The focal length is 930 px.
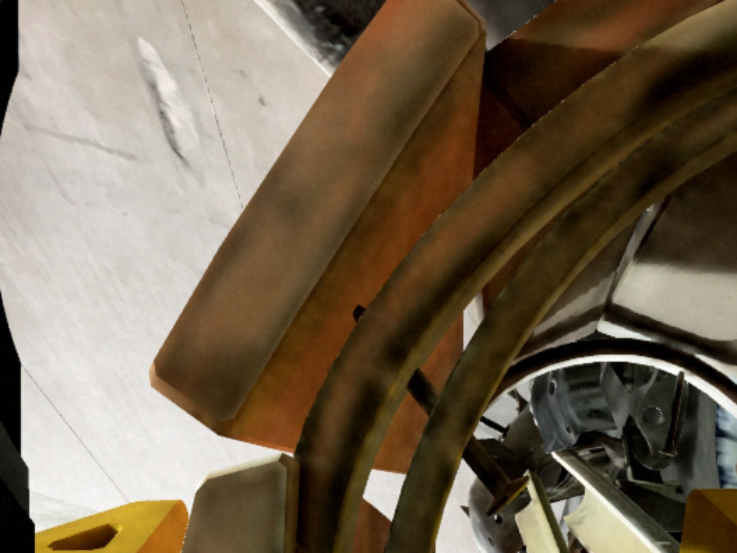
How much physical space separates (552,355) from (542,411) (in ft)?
1.325

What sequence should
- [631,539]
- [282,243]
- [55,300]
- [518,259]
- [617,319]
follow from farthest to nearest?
[55,300] → [631,539] → [617,319] → [518,259] → [282,243]

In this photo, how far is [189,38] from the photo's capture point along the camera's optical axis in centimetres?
64.4

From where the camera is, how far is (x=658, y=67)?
0.084 m

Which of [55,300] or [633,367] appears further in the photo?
[55,300]

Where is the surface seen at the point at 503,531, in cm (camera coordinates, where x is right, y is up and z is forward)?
(10.8, -20.3, 74.7)

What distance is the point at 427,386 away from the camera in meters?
0.089

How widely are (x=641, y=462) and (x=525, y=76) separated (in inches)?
21.95

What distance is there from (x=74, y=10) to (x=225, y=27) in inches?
4.64

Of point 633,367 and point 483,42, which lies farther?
point 633,367

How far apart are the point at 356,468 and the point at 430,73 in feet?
0.112

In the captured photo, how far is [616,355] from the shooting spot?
0.261 meters

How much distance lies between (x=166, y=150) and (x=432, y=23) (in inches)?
28.03

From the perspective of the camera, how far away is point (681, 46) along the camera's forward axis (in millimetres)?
84

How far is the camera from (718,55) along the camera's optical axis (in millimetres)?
83

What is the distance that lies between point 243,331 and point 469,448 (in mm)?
26

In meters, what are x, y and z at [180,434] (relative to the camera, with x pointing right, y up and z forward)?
(-0.268, -0.226, 1.338)

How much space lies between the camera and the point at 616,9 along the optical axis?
88 millimetres

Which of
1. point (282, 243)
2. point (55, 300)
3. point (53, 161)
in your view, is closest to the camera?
point (282, 243)

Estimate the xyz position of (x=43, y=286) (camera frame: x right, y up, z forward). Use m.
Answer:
(-0.369, -0.012, 1.060)

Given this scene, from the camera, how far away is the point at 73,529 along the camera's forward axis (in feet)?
0.302

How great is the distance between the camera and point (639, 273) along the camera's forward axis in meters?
0.229

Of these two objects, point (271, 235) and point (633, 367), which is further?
point (633, 367)
